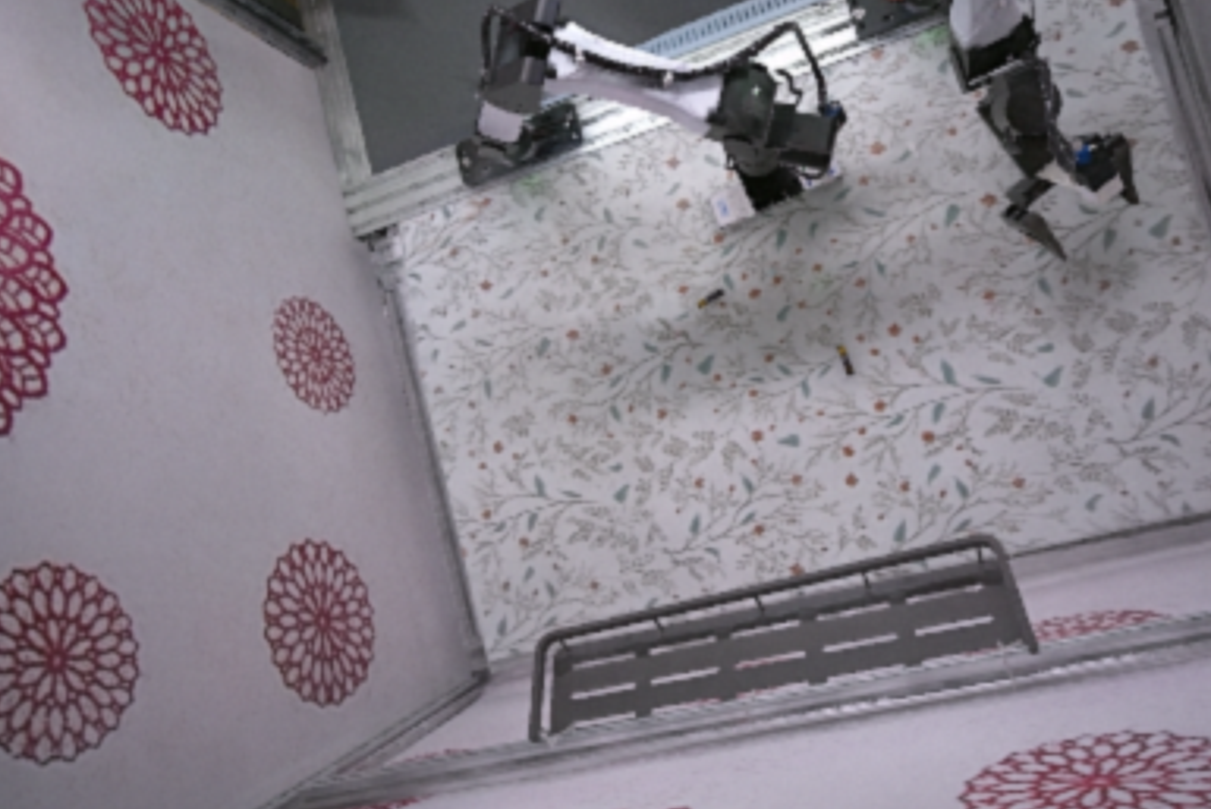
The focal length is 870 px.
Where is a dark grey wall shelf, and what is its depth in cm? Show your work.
Position in the image: (986, 574)
Opposite edges: (764, 582), (783, 685)
Span in the image = sqrt((783 - 764)^2 + (685 - 582)^2) = 105 px
Actual span: about 9.9 cm
Distance = focal length * actual span / span in the image = 870 * 9.9 / 105 = 82.0 cm
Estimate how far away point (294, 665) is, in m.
1.038
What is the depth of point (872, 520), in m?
1.192
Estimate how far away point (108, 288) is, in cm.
92.5
